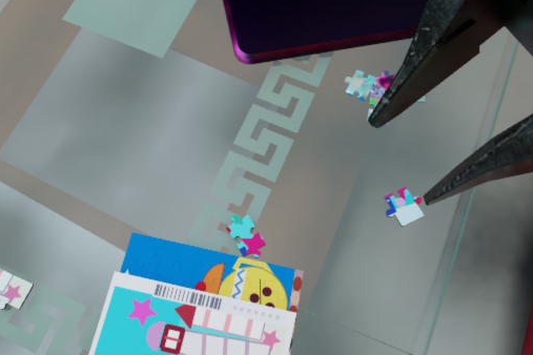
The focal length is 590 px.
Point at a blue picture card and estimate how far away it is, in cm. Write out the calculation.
Location: (170, 267)
Opposite edges: (126, 251), (300, 292)
Size in the image = sqrt((300 - 126)^2 + (292 - 251)^2) = 179 px
Actual size ≈ 10.2 cm
Distance from the camera = focal length * actual size / size in the image = 590 * 10.2 / 179 = 33.6 cm
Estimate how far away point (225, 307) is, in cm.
32.3
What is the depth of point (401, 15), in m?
0.389
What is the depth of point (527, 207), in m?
0.791
